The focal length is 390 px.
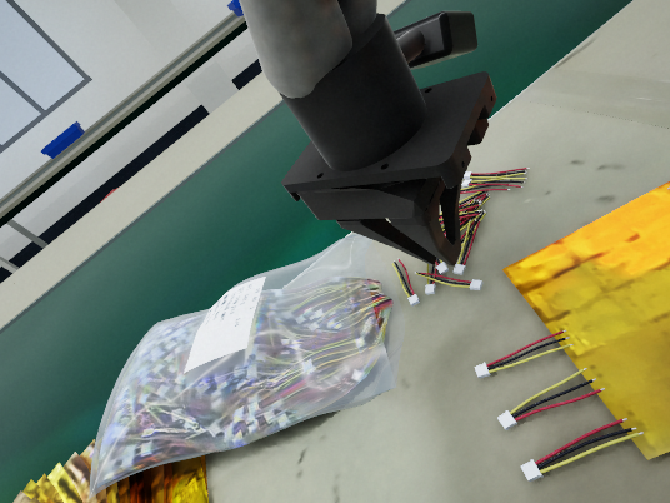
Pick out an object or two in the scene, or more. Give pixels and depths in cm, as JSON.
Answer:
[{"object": "wired plug", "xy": [528, 469], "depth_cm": 18.0}]

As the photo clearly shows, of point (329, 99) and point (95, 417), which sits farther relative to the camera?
point (95, 417)

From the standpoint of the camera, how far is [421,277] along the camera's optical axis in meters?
0.29

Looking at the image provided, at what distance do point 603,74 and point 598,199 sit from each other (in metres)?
0.15

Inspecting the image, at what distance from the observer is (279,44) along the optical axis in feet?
0.45

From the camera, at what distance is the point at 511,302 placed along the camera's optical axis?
0.782ft

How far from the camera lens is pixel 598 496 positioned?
0.540ft

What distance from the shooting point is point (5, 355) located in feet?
2.26

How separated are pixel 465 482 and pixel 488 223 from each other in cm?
16.9

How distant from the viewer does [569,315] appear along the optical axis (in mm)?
213

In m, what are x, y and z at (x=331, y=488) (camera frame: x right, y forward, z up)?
(-0.002, 0.225, -0.132)

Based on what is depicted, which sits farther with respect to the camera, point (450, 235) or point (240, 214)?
point (240, 214)

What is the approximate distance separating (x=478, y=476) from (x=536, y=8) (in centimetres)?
52.9

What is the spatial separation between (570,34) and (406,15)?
16.31 inches

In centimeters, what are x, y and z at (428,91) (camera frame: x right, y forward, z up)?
(4.8, 20.0, 8.2)

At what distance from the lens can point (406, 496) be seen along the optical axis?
0.20 meters

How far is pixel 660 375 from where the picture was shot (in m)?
0.17

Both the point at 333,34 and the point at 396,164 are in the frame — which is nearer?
the point at 333,34
